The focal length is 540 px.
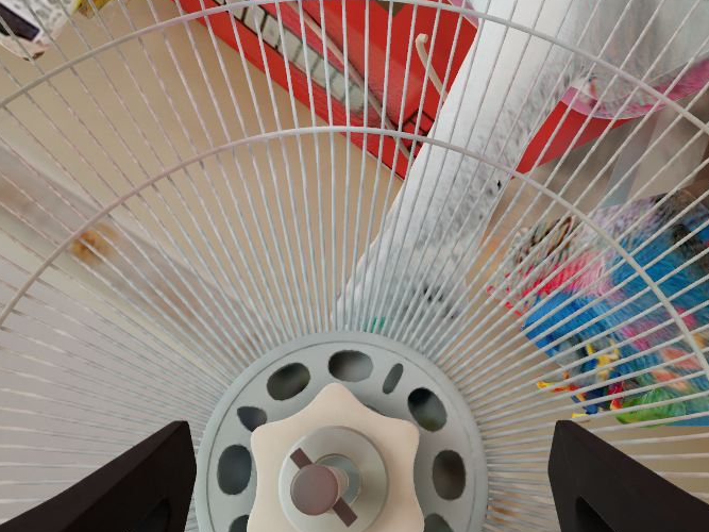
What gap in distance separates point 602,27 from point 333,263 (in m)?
0.259

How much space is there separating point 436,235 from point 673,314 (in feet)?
0.332

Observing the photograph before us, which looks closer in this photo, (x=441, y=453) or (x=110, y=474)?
(x=110, y=474)

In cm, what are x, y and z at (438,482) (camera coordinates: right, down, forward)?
(2.8, 7.2, 17.9)

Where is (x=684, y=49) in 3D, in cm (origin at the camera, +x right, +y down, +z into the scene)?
(20.3, -13.3, 33.4)

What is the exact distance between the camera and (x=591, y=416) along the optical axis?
18.2 cm

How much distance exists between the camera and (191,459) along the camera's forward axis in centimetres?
11.1

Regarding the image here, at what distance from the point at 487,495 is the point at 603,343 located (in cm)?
48.5

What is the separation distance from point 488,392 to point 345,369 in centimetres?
5.0

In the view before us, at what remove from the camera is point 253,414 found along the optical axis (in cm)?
18.7

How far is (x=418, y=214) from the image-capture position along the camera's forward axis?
0.838 feet

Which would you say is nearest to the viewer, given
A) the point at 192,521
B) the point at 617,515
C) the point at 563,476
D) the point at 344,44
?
the point at 617,515

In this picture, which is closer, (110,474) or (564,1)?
(110,474)

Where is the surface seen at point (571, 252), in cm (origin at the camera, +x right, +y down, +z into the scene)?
(25.5, -1.5, 63.2)

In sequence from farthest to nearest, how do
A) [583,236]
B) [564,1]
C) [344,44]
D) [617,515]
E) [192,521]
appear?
[583,236] → [564,1] → [344,44] → [192,521] → [617,515]

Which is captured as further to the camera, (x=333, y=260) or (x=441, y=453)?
(x=333, y=260)

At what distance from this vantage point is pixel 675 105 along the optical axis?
0.704ft

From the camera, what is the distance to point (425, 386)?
0.184 m

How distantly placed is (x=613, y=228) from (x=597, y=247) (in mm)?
28

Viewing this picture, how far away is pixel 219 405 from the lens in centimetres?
18.2

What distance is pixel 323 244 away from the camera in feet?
0.680

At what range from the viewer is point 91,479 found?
0.082 meters

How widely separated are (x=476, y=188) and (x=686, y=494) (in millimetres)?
212
